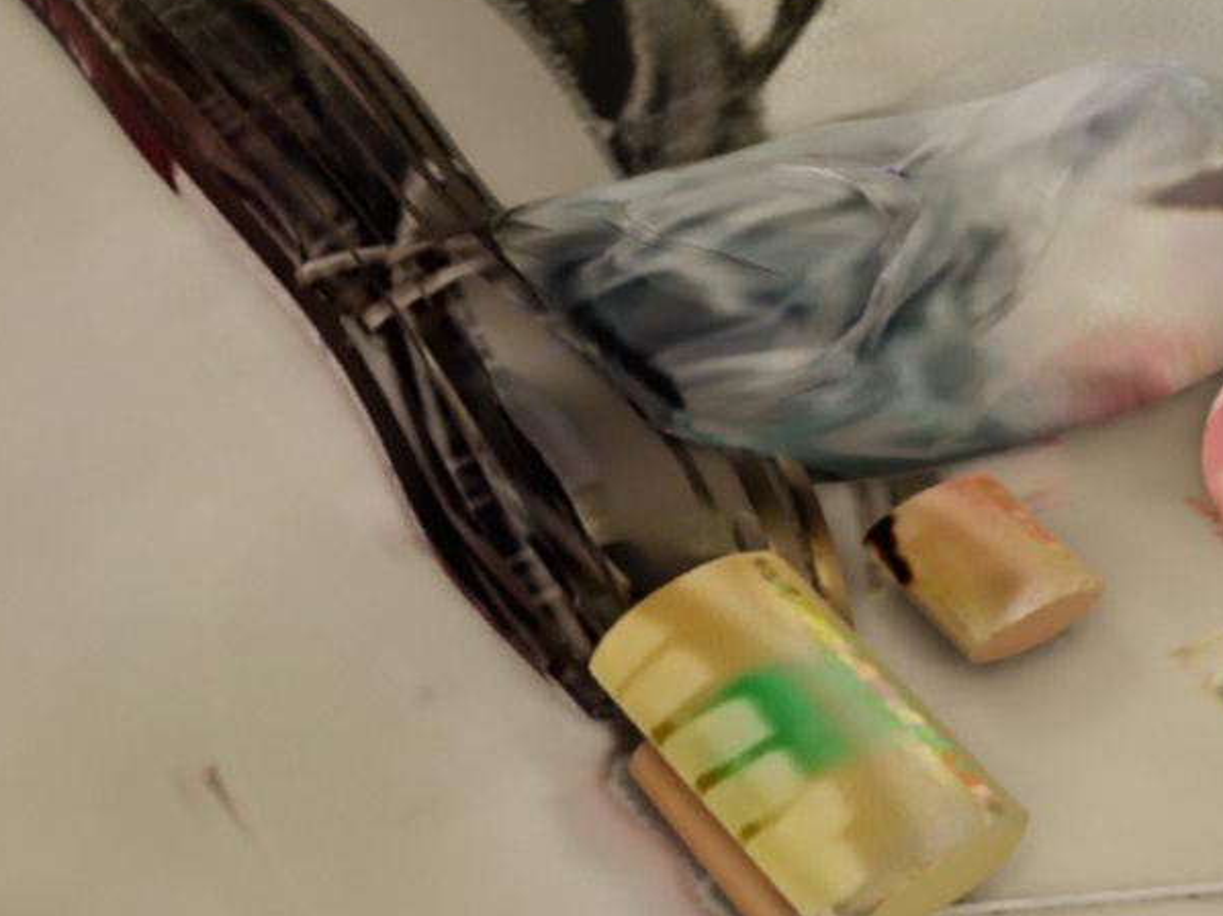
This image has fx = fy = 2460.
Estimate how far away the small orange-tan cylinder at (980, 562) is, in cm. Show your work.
Physical size ≈ 9.5 cm
Endpoints: (916, 494), (1051, 636)
Size in pixels = sqrt((1051 - 916)^2 + (636 - 494)^2) = 196 px
Distance = focal length * physical size / size in pixels = 2460 * 9.5 / 196 = 119.2 cm
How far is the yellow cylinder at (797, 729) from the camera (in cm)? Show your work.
Physical size ≈ 19.4 cm
Endpoints: (669, 582), (950, 903)
Size in pixels = sqrt((950 - 669)^2 + (903 - 582)^2) = 427 px
Distance = focal length * physical size / size in pixels = 2460 * 19.4 / 427 = 111.8 cm
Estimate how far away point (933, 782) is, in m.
1.068
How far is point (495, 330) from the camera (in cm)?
130.3
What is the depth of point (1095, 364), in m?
1.272
